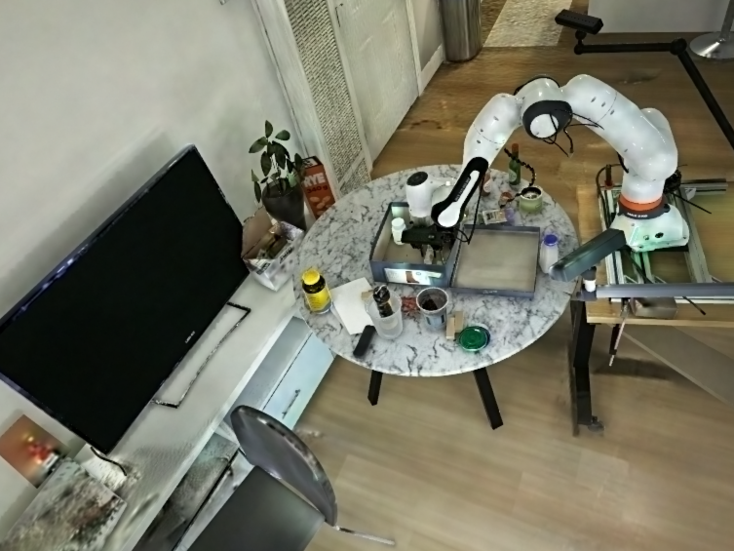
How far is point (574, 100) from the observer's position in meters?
1.344

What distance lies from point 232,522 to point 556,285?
1.300 metres

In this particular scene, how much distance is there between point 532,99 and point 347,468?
5.346 feet

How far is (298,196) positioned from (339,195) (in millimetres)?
863

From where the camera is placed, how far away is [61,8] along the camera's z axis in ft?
5.195

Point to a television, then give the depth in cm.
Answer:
(138, 288), 174.9 cm

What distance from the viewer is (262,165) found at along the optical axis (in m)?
2.057

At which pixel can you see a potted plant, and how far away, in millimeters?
(285,197), 2166 millimeters

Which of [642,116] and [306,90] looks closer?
[642,116]

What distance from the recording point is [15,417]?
1691 mm

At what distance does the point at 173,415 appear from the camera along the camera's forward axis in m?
1.847

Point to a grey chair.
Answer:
(257, 515)

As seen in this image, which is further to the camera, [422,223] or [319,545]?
[319,545]

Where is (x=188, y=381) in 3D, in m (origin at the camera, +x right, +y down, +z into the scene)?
(-0.661, 0.394, 1.934)

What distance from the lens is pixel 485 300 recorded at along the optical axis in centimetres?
173.8

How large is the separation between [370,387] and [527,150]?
1989mm

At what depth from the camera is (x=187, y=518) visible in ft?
5.909

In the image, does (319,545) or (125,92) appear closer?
(125,92)

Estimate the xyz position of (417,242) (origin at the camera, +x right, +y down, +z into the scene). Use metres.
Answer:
(0.167, -0.109, 1.720)

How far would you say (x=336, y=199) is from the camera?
121.17 inches

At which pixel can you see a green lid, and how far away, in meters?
(466, 337), 1.647 meters
